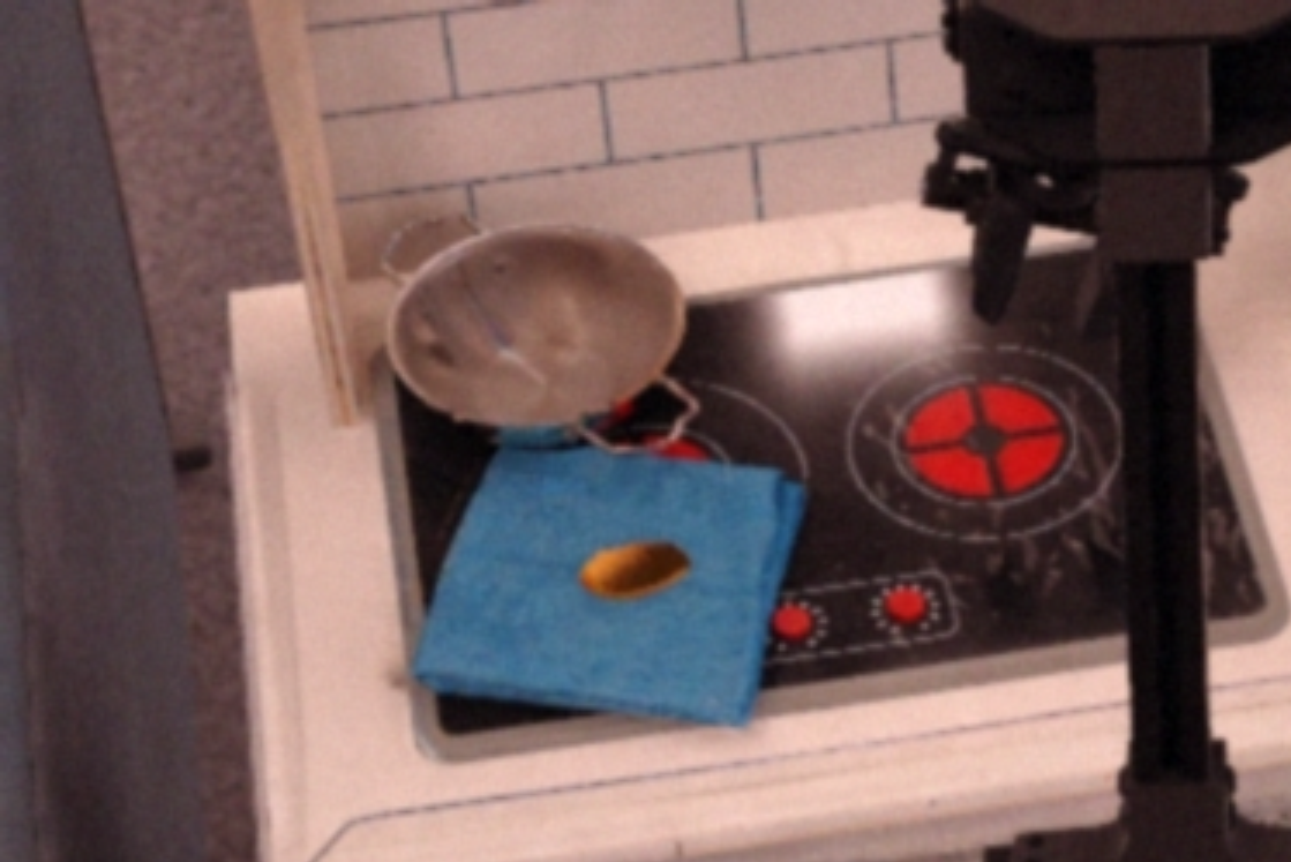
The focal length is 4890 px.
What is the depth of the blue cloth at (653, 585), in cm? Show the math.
True size ≈ 11.0 cm
Opposite edges: (443, 561), (775, 600)
Apparent size = sqrt((775 - 443)^2 + (600 - 561)^2) = 334 px
Depth = focal length * true size / apparent size = 4890 * 11.0 / 334 = 161.0 cm
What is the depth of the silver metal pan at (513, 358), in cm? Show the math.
True size ≈ 9.7 cm
Opposite edges: (388, 325), (678, 345)
Apparent size = sqrt((678 - 388)^2 + (345 - 325)^2) = 291 px
Depth = focal length * true size / apparent size = 4890 * 9.7 / 291 = 163.0 cm
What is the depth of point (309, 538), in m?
1.611
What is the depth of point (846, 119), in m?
1.683
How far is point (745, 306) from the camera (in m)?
1.673
